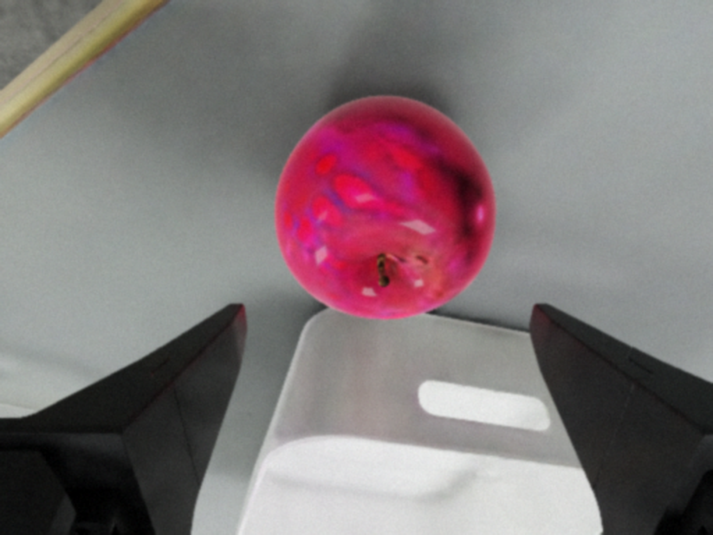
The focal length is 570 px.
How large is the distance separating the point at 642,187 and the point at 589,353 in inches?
5.88

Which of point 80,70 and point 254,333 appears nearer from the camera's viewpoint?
point 80,70

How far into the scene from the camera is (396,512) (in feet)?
1.715

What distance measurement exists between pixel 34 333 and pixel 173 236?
5.59 inches

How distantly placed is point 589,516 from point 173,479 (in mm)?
311

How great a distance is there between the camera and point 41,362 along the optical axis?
383 millimetres

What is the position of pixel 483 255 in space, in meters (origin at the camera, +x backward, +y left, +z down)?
(-0.199, -0.044, -0.004)

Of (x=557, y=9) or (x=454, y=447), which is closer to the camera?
(x=557, y=9)

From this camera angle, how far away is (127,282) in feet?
1.035

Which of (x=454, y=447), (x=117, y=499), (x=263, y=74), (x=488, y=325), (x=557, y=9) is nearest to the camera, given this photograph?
(x=117, y=499)

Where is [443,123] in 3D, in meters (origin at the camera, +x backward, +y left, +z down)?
(-0.194, -0.030, -0.049)

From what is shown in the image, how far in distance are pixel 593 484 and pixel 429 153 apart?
10.4 centimetres

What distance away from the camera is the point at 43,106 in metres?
0.232

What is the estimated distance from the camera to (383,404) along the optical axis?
27.6 cm

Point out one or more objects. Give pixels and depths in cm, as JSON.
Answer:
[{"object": "red apple", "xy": [410, 215], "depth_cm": 17.7}]

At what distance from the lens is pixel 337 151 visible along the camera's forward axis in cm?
18.2

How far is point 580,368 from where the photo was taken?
5.54 inches

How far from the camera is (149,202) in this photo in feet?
0.885
